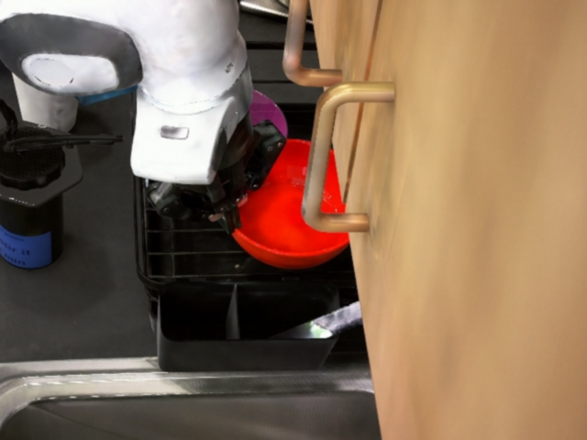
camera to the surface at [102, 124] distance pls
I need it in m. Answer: 1.61 m
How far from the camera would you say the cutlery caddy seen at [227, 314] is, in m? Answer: 1.36 m
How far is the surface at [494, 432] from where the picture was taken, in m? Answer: 0.57 m
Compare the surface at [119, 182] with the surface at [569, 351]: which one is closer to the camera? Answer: the surface at [569, 351]
